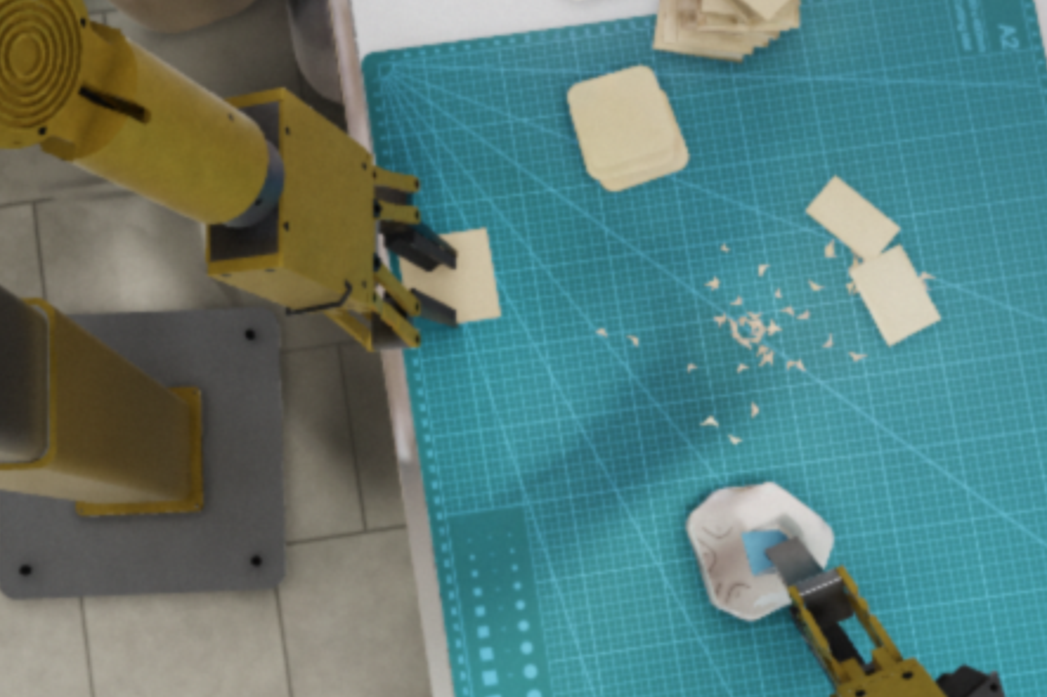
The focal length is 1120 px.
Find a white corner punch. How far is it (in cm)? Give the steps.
Pixel: (729, 556)
Endpoints: (707, 591), (797, 501)
Span in pixels = √((797 − 707)² + (591 − 501)²) = 127 px
Physical span ≈ 7.8 cm
Distance = focal length × physical span / span in pixels = 1120 × 7.8 / 127 = 68.8 cm
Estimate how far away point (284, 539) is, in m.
1.746
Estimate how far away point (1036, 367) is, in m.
0.726
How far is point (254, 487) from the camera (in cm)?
175.4
